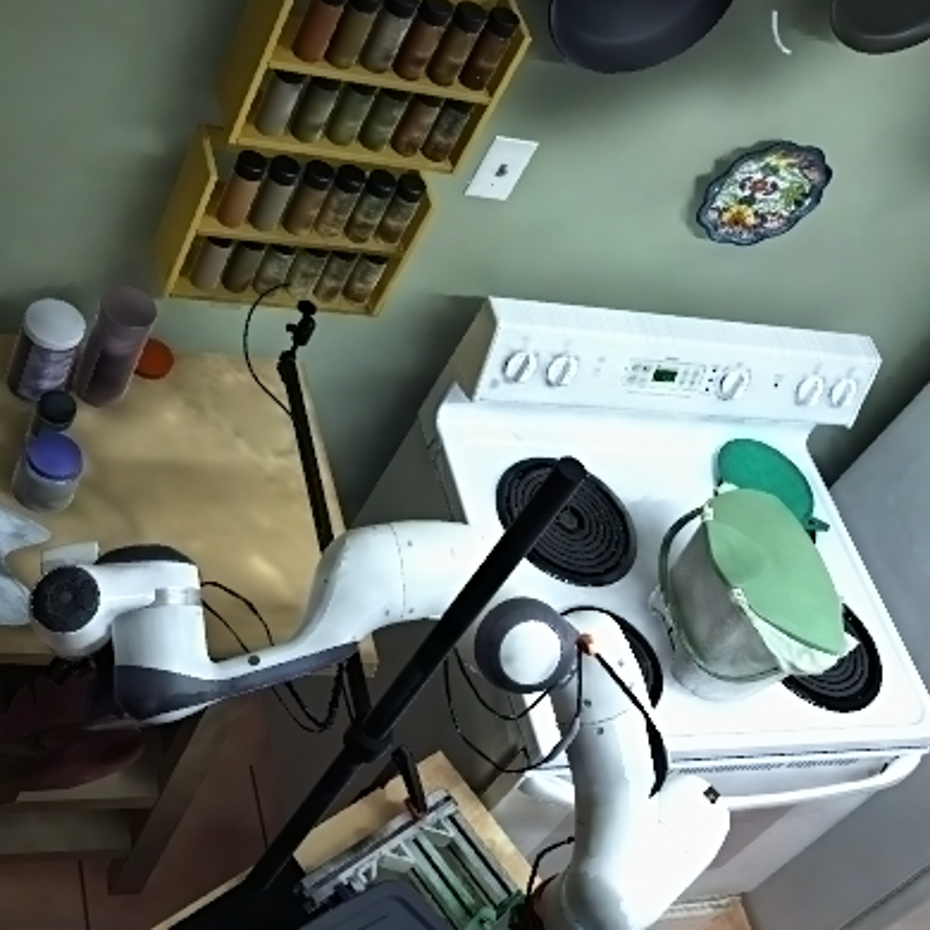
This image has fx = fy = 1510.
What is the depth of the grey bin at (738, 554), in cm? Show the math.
Physical size ≈ 28.7 cm
Edges: (694, 508), (778, 681)
Size in pixels = √((778 - 694)² + (681 - 508)²) = 192 px
Distance = focal length · physical size / size in pixels = 1510 · 28.7 / 192 = 225.7 cm
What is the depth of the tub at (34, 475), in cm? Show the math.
Physical size ≈ 10.8 cm
Edges: (33, 510), (63, 434)
Size in pixels = √((63 - 33)² + (510 - 434)²) = 82 px
Distance = focal length · physical size / size in pixels = 1510 · 10.8 / 82 = 198.9 cm
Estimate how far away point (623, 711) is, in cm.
169.5
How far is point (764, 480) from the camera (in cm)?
261.9
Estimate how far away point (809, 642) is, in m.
2.10
